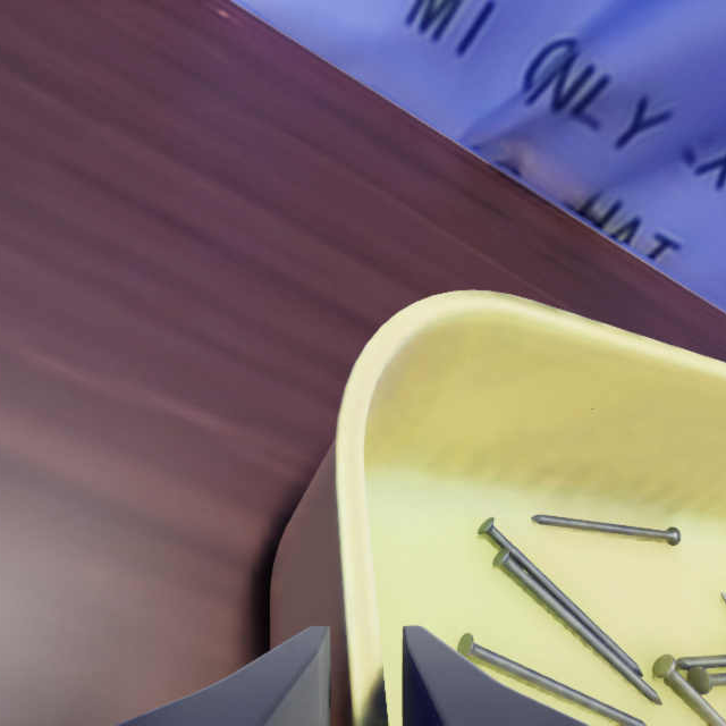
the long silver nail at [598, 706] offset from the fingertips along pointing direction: 2.8 inches.
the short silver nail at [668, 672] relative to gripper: Right by 3.2 inches; down by 2.3 inches; forward by 3.4 inches.
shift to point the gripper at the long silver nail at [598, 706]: Right by 2.3 inches; down by 2.2 inches.
